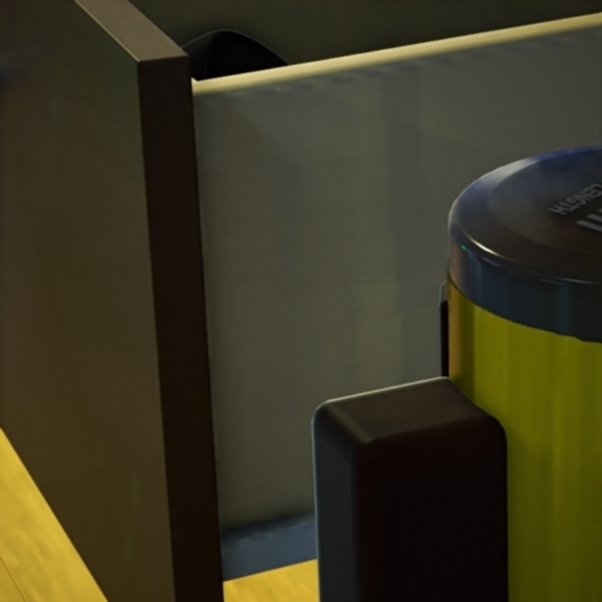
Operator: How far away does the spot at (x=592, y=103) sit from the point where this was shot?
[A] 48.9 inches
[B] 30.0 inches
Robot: B
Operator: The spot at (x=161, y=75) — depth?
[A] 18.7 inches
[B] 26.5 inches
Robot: B
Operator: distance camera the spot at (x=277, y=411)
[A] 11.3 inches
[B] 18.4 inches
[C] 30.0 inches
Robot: C
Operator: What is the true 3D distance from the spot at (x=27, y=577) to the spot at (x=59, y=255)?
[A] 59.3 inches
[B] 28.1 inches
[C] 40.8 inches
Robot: A
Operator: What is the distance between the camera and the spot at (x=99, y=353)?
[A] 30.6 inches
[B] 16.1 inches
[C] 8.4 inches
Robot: A
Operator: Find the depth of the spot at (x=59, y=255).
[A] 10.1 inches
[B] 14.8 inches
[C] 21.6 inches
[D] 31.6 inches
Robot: D
